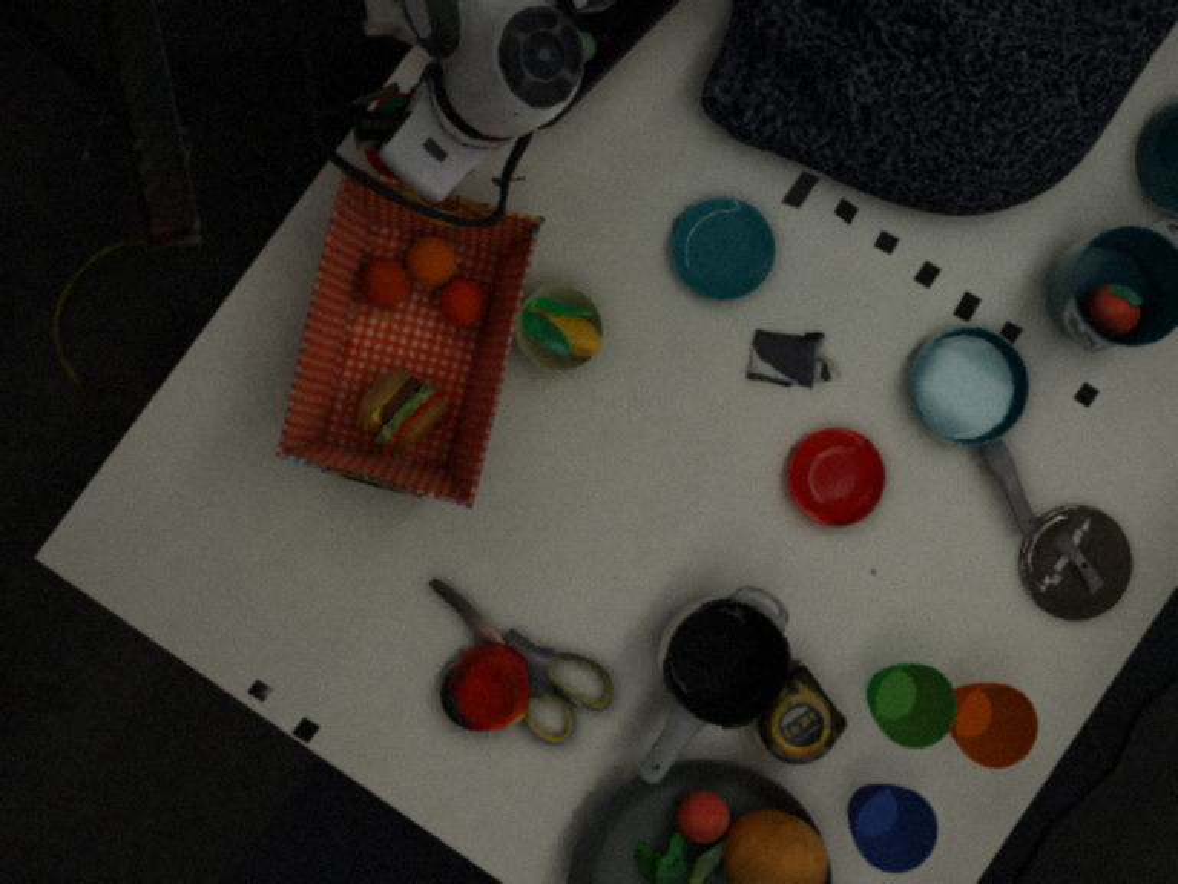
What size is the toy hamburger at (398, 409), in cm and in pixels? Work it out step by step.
Actual size: about 6.8 cm
Edges: (372, 436), (425, 383)
Apparent size = sqrt((425 - 372)^2 + (436 - 383)^2) = 75 px
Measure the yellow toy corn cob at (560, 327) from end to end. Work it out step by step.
Actual size: about 8.2 cm
Edges: (521, 313), (602, 344)
Apparent size = sqrt((602 - 521)^2 + (344 - 313)^2) = 87 px
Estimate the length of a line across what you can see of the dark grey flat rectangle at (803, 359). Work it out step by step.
Actual size: about 8.3 cm
Edges: (748, 358), (834, 361)
Apparent size = sqrt((834 - 748)^2 + (361 - 358)^2) = 86 px
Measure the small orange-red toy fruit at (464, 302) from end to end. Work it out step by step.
Actual size: about 4.5 cm
Edges: (438, 302), (487, 302)
Apparent size = 487 - 438 = 49 px
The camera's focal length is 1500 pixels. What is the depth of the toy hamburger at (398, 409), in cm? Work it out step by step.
Distance = focal length * actual size / apparent size = 1500 * 6.8 / 75 = 136.0 cm
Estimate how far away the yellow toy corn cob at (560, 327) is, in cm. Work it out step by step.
Distance = focal length * actual size / apparent size = 1500 * 8.2 / 87 = 141.4 cm
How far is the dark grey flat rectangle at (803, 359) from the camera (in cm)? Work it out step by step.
Distance = focal length * actual size / apparent size = 1500 * 8.3 / 86 = 144.8 cm
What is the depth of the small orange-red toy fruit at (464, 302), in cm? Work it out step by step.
Distance = focal length * actual size / apparent size = 1500 * 4.5 / 49 = 137.8 cm
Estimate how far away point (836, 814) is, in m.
1.45
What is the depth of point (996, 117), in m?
1.36
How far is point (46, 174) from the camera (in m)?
2.17
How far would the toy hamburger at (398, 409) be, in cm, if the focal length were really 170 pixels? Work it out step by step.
Distance = focal length * actual size / apparent size = 170 * 6.8 / 75 = 15.4 cm
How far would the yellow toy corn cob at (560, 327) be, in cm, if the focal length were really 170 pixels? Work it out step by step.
Distance = focal length * actual size / apparent size = 170 * 8.2 / 87 = 16.0 cm
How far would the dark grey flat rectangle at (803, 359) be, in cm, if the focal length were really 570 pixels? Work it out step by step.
Distance = focal length * actual size / apparent size = 570 * 8.3 / 86 = 55.0 cm
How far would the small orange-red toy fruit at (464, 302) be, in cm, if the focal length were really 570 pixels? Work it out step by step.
Distance = focal length * actual size / apparent size = 570 * 4.5 / 49 = 52.3 cm
